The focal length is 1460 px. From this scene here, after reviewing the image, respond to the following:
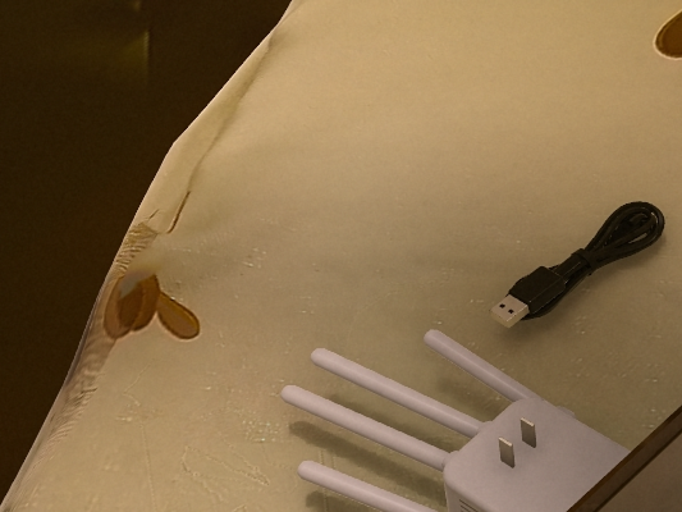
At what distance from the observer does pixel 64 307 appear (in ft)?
5.108

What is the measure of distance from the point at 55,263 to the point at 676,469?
1.233m

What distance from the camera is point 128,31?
6.444 ft

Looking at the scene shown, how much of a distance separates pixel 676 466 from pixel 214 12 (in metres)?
1.587

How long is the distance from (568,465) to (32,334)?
1065mm

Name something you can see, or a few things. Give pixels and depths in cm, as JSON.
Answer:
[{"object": "black usb cable", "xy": [613, 232], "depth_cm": 67.2}, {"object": "white wifi repeater", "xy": [494, 462], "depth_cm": 55.4}]

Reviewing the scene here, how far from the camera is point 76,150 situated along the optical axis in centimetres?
177.3

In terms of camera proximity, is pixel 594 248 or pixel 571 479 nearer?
pixel 571 479

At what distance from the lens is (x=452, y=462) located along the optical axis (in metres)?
0.557

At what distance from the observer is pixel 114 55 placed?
192.3 centimetres

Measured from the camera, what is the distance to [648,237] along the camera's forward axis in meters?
0.667

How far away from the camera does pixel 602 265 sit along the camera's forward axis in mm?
663

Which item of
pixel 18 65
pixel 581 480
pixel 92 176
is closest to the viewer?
pixel 581 480

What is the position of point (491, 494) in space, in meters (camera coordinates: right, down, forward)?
(0.056, 0.089, 0.543)

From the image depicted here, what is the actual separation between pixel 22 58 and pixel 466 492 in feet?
5.000

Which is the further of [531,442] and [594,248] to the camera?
[594,248]

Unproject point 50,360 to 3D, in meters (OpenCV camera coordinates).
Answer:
(-0.297, 0.107, 1.498)

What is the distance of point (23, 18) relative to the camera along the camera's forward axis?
2.030m
